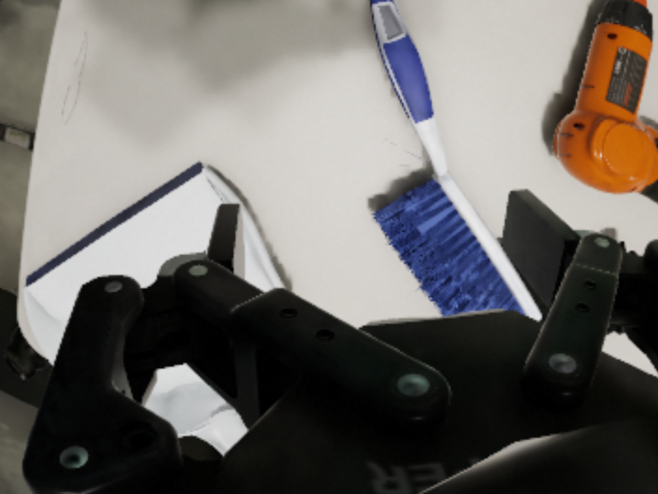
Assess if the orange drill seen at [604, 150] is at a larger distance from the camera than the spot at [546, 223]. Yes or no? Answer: yes
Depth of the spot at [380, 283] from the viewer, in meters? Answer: 0.448 m
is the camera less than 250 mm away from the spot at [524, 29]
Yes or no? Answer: no
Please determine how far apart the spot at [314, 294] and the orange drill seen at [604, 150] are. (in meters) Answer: 0.264 m
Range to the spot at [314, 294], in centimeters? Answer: 45.2 cm
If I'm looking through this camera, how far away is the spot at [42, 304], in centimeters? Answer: 44.7 cm
